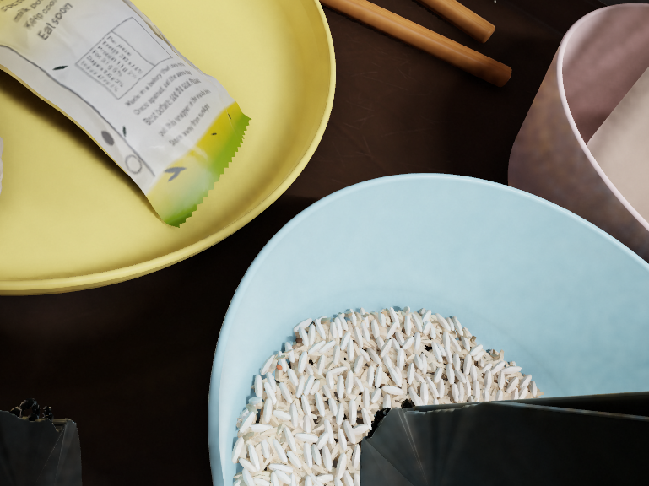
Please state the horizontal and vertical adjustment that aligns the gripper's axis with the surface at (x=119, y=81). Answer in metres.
Left by 0.032 metres, then up by 0.062 metres
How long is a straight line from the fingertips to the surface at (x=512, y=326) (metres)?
0.122 metres
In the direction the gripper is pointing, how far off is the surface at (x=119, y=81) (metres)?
0.105 metres
